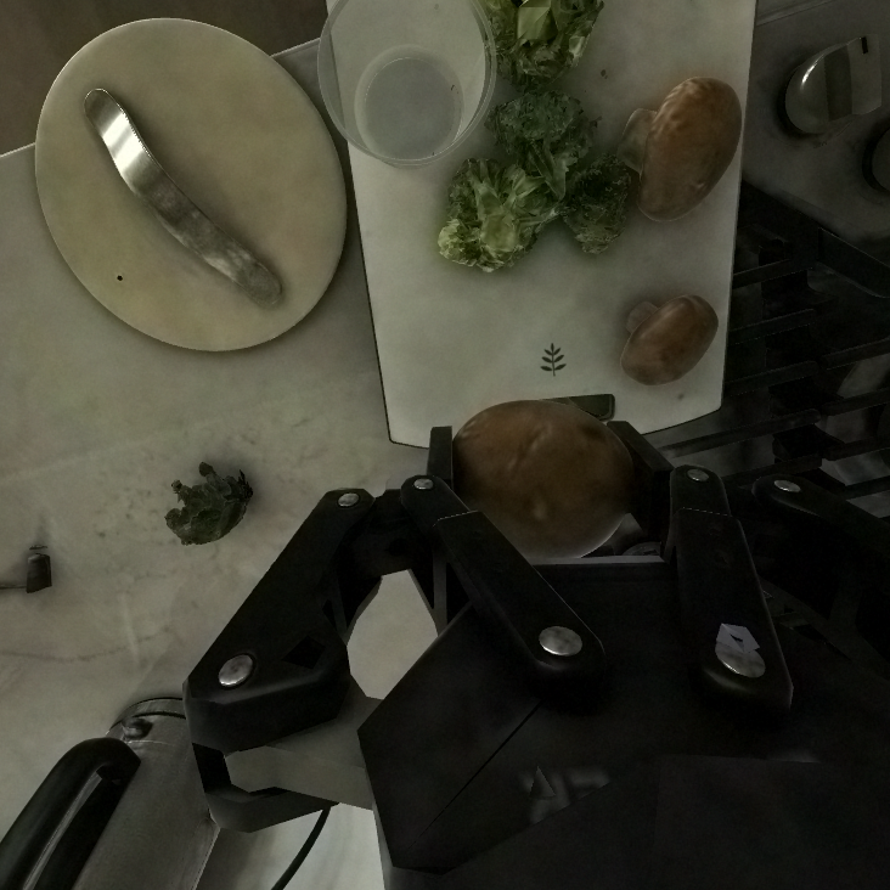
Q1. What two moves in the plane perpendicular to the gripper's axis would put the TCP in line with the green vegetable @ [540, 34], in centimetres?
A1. 1.2 centimetres to the right, 15.7 centimetres up.

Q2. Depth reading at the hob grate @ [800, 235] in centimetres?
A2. 26.6 centimetres.

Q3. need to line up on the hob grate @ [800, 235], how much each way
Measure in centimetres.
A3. 17.9 centimetres to the right, 7.2 centimetres up.

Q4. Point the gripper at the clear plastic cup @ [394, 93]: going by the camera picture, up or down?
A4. Up.

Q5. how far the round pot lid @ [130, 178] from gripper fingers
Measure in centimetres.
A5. 27.2 centimetres.

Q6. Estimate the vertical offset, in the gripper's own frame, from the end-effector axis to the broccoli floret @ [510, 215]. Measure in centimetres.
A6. 8.1 centimetres up.

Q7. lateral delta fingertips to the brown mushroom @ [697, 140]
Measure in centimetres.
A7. 7.9 centimetres to the right.

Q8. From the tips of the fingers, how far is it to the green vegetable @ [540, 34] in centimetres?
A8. 18.1 centimetres.

